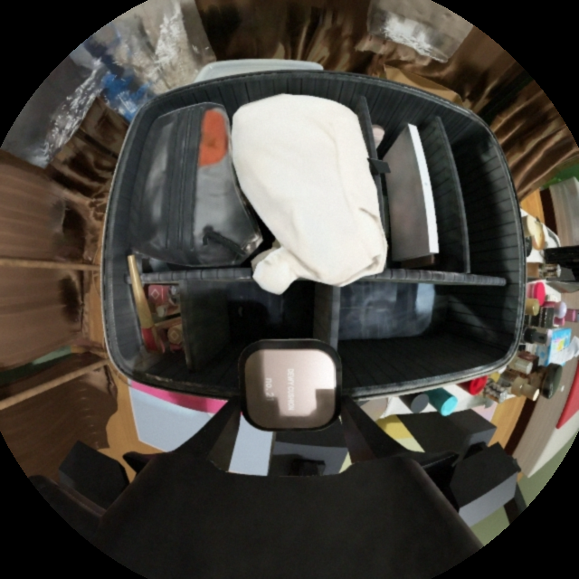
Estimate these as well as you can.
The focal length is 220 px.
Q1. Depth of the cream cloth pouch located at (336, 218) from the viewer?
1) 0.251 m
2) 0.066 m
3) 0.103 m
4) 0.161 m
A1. 4

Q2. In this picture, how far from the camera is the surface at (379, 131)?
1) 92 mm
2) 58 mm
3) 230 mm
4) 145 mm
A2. 3

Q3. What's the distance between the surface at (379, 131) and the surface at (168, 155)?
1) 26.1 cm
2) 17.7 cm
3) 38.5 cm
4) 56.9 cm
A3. 1

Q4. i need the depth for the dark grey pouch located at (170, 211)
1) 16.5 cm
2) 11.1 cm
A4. 1

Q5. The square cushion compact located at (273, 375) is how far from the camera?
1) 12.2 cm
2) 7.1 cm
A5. 1

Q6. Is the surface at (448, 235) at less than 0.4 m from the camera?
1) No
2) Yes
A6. 2

